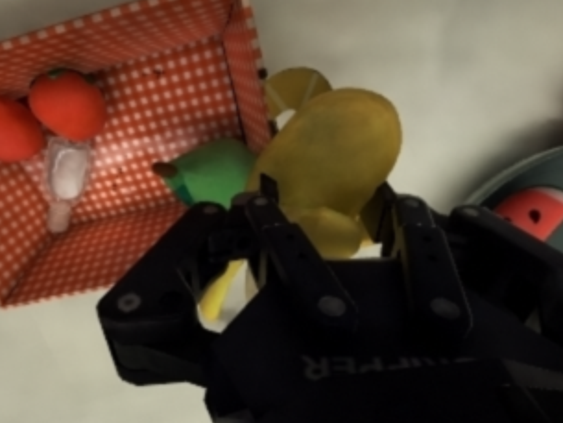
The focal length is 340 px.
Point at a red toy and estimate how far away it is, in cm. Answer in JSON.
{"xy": [67, 98], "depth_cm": 24.0}
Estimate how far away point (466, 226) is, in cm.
11.7
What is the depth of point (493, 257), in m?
0.119
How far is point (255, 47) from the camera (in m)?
0.194
